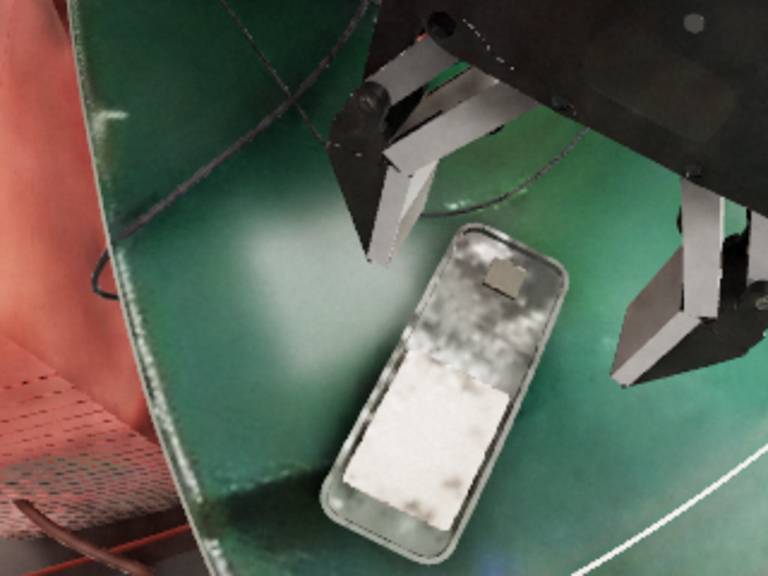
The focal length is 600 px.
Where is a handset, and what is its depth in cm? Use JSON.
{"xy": [481, 380], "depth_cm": 20.4}
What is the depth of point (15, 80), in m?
0.308
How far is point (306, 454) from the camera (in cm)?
19.8
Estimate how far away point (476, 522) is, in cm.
19.4
